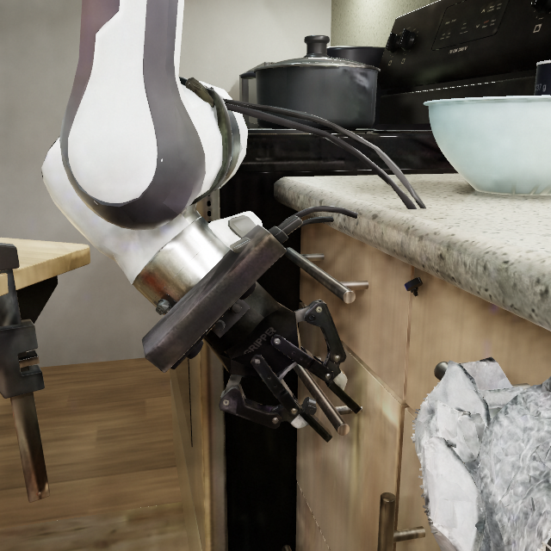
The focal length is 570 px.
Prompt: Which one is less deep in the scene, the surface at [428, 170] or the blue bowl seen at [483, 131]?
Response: the blue bowl seen at [483, 131]

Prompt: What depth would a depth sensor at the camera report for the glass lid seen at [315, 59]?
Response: 0.793 m

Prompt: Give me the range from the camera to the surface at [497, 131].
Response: 0.465 m

